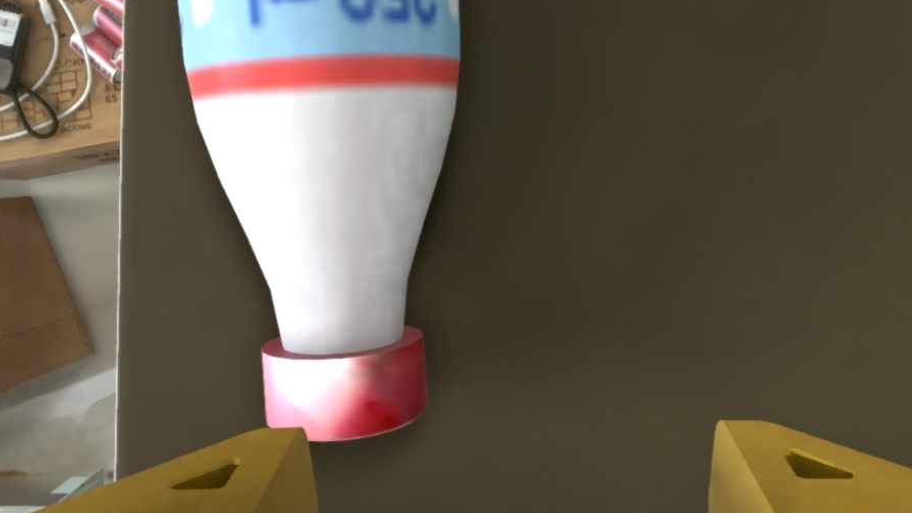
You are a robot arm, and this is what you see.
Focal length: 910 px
Operator: From the fingertips, how far forward (along the gripper axis) is point (148, 30)?
a) 9 cm
b) 16 cm
Robot: a)
Operator: Gripper tips nearest to the bleach bottle at (297, 151) or point (493, 62)?
a) the bleach bottle at (297, 151)
b) point (493, 62)
Robot: a)
Operator: Work out how much the end effector should move sideways and vertically to point at point (148, 30).
a) right by 7 cm and up by 1 cm
b) left by 7 cm and up by 1 cm
Robot: b)
